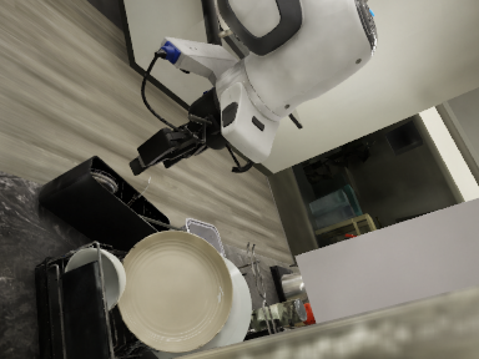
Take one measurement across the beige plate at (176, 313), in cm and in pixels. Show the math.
Real size ≈ 22.6 cm
Edges: (175, 230), (175, 352)
Size in pixels = 352 − 230 = 122 px
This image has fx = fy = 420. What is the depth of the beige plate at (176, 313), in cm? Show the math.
Distance from the camera = focal length × real size ÷ size in pixels = 420 × 22.6 ÷ 122 = 77.8 cm
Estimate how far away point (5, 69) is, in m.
2.244
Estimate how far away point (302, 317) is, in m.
1.427
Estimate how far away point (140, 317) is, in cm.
78.6
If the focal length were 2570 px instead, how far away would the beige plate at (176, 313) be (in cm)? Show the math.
Distance from the camera = focal length × real size ÷ size in pixels = 2570 × 22.6 ÷ 122 = 476.1 cm
